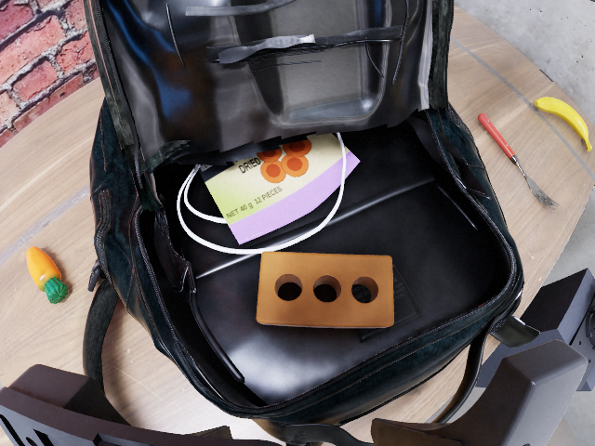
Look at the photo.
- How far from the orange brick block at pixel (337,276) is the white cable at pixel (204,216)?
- Roughly 5.0 inches.
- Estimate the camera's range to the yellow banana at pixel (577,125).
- Roughly 17.0 inches.
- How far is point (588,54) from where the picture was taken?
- Roughly 15.5 inches.
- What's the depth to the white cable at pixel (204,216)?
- Roughly 10.3 inches.
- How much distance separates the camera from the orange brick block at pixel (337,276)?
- Roughly 8.6 inches.
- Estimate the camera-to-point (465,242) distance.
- Roughly 10.1 inches.
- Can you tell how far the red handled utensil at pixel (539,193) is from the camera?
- Roughly 14.5 inches.
